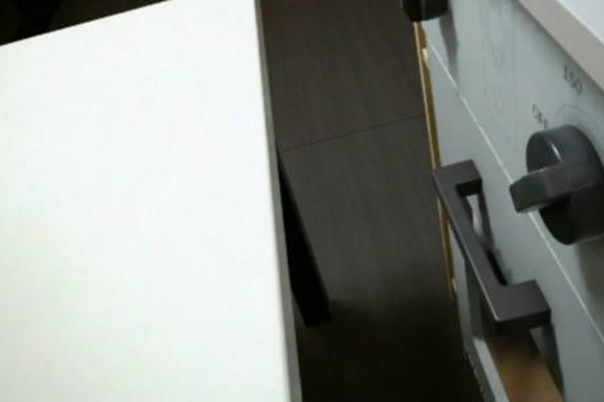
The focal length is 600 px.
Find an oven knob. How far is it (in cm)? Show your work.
Position in the image: (578, 215)
Endpoints: (544, 129), (573, 243)
Apparent size = sqrt((573 - 544)^2 + (243 - 129)^2) = 118 px
Physical size ≈ 3.8 cm
Depth = focal length * physical size / apparent size = 600 * 3.8 / 118 = 19.3 cm
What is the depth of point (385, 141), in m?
1.03
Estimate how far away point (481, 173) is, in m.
0.36
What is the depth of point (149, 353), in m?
0.25
